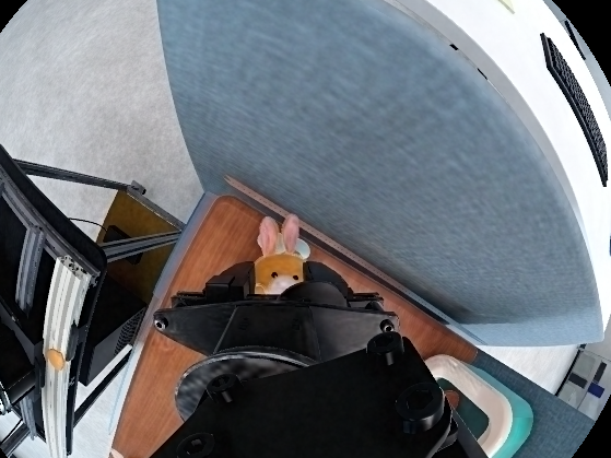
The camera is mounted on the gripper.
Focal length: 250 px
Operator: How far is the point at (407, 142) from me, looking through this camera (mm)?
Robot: It's roughly 106 millimeters from the lens.
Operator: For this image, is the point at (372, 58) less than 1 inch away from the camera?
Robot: No
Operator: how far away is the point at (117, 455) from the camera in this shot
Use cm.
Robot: Looks like 18.0 centimeters.
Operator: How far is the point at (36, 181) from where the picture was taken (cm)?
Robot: I'd say 64.7 centimeters.
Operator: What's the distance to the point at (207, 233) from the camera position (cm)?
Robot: 20.0 centimeters or so.
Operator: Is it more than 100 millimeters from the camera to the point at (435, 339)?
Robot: Yes
